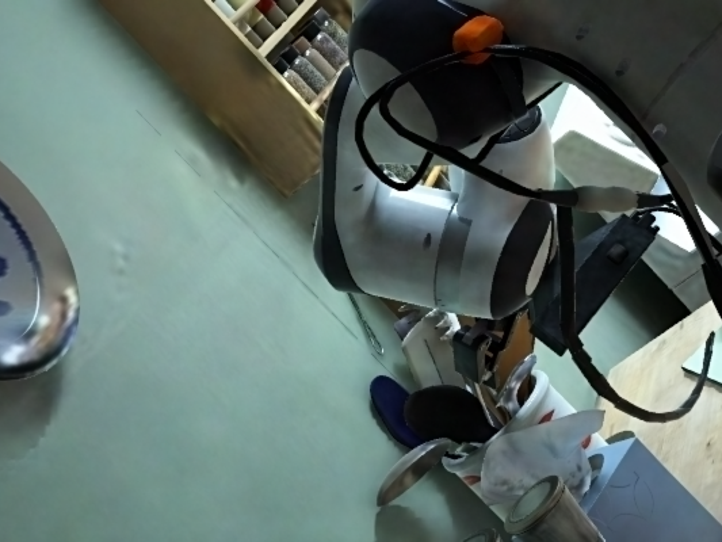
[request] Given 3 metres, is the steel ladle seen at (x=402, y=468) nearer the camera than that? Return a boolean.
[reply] True
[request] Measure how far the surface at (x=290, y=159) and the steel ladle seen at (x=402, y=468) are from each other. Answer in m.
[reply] roughly 0.41 metres
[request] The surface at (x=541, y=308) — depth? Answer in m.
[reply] 1.41 metres, roughly.
